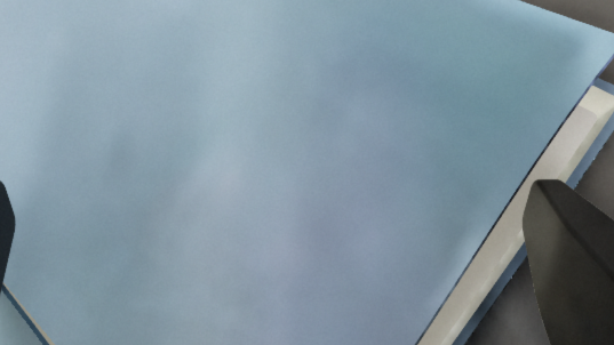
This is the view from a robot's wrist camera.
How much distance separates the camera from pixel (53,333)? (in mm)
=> 149 millimeters from the camera.
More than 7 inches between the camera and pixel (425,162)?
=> no
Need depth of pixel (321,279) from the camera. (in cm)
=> I'd say 12.3 centimeters.
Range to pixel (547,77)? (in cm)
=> Somewhere near 11.1 centimeters.
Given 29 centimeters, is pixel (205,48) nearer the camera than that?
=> yes
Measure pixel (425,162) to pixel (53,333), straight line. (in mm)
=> Estimated: 89 millimeters.
